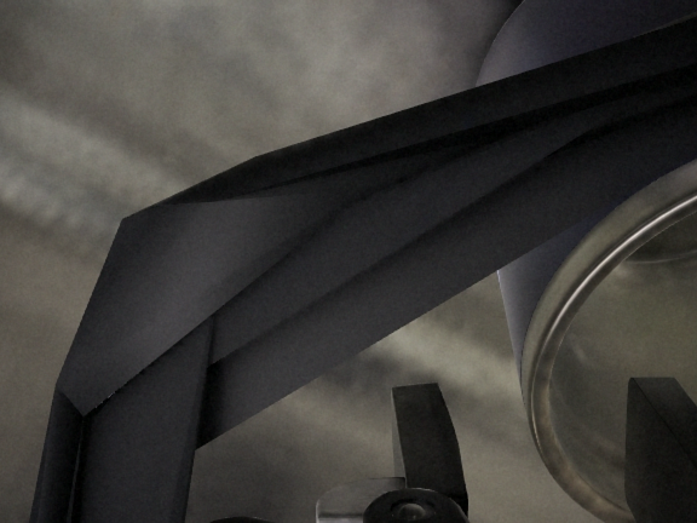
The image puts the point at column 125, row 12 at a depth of 24.2 cm.
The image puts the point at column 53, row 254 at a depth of 25.8 cm.
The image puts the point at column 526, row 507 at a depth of 30.3 cm.
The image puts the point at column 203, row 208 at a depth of 7.5 cm.
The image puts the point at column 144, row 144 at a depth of 26.3 cm.
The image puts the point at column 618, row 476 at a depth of 21.0 cm.
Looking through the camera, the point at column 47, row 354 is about 24.1 cm away.
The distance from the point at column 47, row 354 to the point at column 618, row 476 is 12.6 cm.
